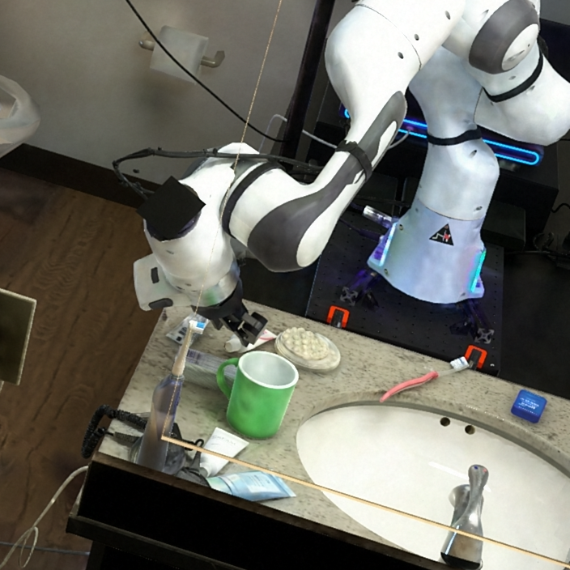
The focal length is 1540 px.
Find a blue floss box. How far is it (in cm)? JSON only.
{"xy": [523, 408], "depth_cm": 210.2}
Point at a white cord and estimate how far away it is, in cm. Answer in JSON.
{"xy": [65, 483], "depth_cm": 182.6}
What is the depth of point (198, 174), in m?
1.794
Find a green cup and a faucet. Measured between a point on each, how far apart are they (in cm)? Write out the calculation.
Green cup: at (261, 407), depth: about 190.9 cm
Faucet: at (471, 512), depth: about 172.0 cm
Gap in the image plane: about 24.4 cm
Depth gap = 190.9 - 172.0 = 18.9 cm
Distance = sqrt(gap in the image plane^2 + depth gap^2) = sqrt(24.4^2 + 18.9^2) = 30.9 cm
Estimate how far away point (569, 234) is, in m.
2.703
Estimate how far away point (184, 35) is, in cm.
380.1
